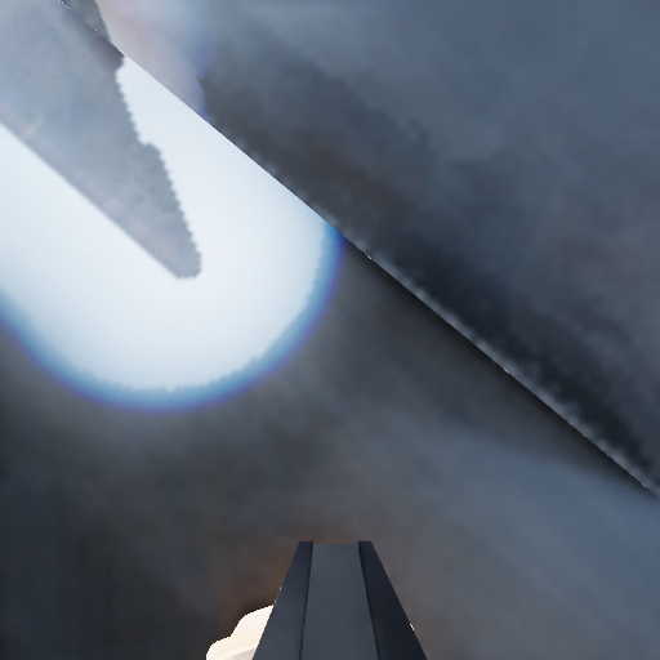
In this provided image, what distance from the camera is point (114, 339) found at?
0.21m

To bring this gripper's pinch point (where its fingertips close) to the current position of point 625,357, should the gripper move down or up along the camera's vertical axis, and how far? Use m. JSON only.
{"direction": "up", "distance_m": 0.068}

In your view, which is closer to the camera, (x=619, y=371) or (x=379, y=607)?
(x=379, y=607)

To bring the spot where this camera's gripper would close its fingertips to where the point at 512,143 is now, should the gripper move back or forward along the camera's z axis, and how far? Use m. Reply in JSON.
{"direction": "back", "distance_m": 0.048}

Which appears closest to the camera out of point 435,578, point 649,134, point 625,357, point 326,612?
point 649,134

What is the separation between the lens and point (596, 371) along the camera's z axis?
0.14 m

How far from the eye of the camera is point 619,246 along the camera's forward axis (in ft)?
0.29

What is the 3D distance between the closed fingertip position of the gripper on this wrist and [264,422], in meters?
0.08

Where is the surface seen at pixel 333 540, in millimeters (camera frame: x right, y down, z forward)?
(1, 93, 196)

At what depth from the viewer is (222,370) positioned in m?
0.21

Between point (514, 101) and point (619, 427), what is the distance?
0.453ft

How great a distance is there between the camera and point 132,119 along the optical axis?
0.22 metres

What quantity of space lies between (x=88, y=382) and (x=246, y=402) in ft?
0.24

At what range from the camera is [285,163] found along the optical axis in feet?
0.62

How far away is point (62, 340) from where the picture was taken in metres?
0.21

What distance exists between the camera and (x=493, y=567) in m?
0.19

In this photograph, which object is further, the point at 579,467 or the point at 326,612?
the point at 579,467

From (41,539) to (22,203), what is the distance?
0.516 ft

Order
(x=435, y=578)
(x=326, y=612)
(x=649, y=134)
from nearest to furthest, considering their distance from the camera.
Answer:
(x=649, y=134)
(x=326, y=612)
(x=435, y=578)

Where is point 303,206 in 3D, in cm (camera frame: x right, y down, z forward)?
(-1.3, -5.9, 21.5)

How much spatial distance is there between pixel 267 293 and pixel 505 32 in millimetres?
155

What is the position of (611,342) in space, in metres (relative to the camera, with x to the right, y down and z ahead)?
(0.075, 0.003, 0.119)

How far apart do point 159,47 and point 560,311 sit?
184mm

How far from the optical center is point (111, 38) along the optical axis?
0.22 metres

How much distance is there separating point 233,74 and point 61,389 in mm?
156

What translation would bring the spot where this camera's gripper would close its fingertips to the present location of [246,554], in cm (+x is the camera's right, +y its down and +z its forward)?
(-3.8, 2.3, 6.2)

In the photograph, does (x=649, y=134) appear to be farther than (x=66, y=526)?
No
